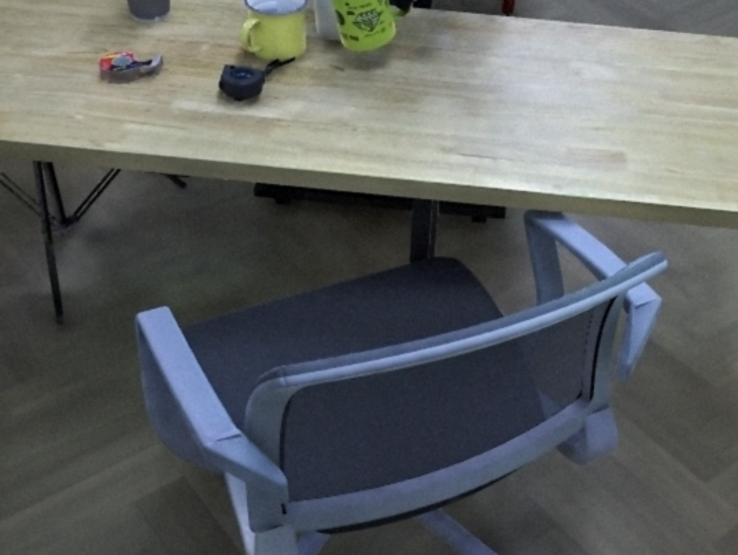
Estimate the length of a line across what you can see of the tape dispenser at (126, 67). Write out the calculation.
Actual span ≈ 9.3 cm
Edges: (98, 67), (163, 67)
Span in pixels = 163 - 98 = 65 px
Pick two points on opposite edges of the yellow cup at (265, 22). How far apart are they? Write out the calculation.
Actual span ≈ 9.6 cm
Edges: (244, 22), (305, 24)
Span in pixels = √((305 - 244)² + (24 - 22)²) = 61 px
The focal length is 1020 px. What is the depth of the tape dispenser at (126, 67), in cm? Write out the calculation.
Depth = focal length × actual span / span in pixels = 1020 × 9.3 / 65 = 145.9 cm
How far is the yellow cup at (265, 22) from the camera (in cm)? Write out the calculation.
Depth = focal length × actual span / span in pixels = 1020 × 9.6 / 61 = 160.5 cm
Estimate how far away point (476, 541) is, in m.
1.547
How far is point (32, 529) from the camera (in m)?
1.714
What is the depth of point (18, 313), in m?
2.099
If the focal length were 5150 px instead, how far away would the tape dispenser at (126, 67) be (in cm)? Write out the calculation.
Depth = focal length × actual span / span in pixels = 5150 × 9.3 / 65 = 736.8 cm
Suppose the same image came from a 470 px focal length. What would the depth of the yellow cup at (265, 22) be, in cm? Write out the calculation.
Depth = focal length × actual span / span in pixels = 470 × 9.6 / 61 = 74.0 cm
